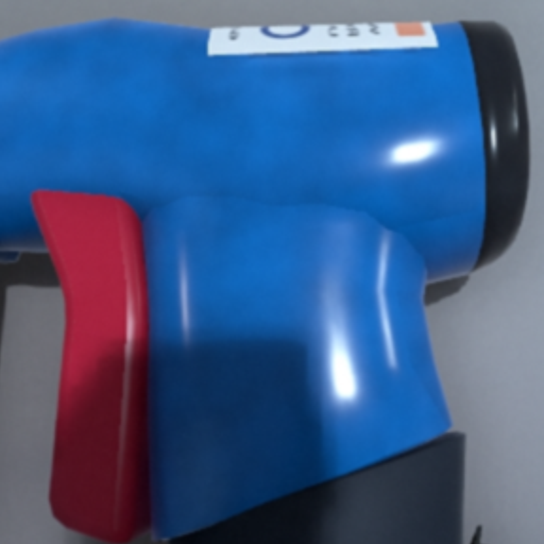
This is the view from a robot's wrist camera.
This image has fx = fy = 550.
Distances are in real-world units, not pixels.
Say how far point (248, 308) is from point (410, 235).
1.1 inches

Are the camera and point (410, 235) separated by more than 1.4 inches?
yes

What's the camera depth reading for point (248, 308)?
3.2 inches

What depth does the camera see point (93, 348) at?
3.4 inches

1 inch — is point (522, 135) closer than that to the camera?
no

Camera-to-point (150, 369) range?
3.5 inches

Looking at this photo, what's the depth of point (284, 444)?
2.9 inches

